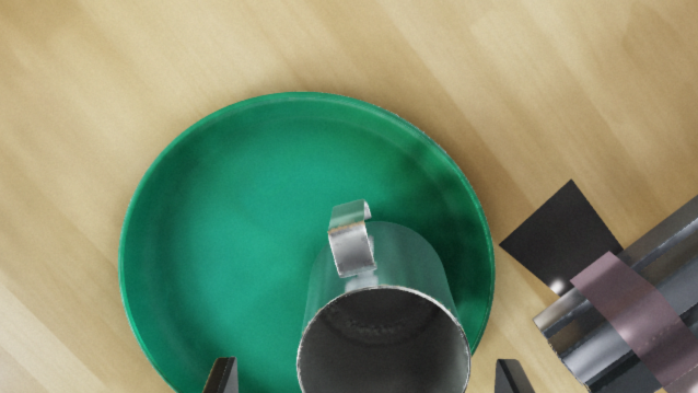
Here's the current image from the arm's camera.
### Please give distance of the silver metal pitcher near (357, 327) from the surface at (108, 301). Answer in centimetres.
That's roughly 13.6cm.

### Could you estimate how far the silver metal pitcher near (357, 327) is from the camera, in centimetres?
Roughly 30.1cm.

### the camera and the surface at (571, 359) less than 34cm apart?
Yes.

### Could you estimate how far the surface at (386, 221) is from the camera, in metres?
0.289m or so.

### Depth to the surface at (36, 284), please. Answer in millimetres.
Roughly 304mm from the viewpoint.

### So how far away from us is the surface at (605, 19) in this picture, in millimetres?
That's 269mm.

